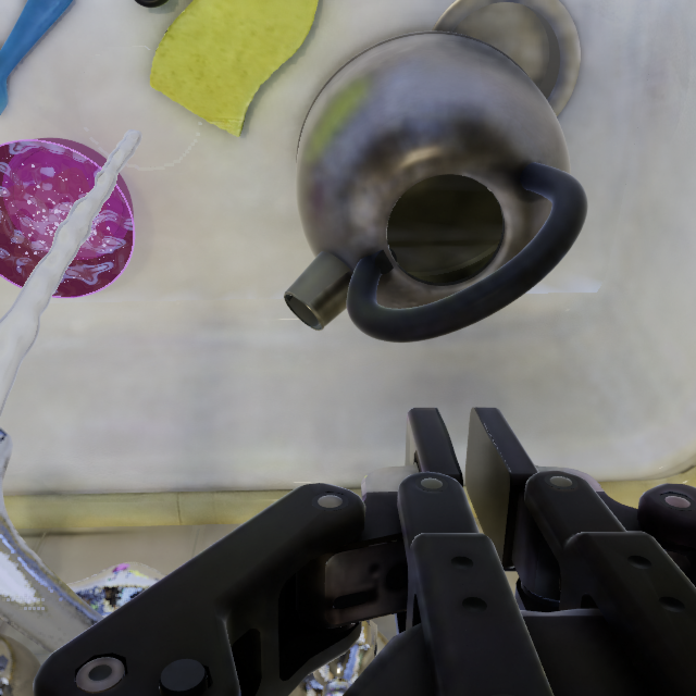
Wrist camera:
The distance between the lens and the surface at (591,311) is 60 centimetres.
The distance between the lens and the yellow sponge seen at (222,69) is 48 centimetres.
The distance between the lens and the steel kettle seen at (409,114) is 41 centimetres.
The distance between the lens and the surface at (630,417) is 53 centimetres.
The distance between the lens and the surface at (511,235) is 43 centimetres.
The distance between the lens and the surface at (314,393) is 56 centimetres.
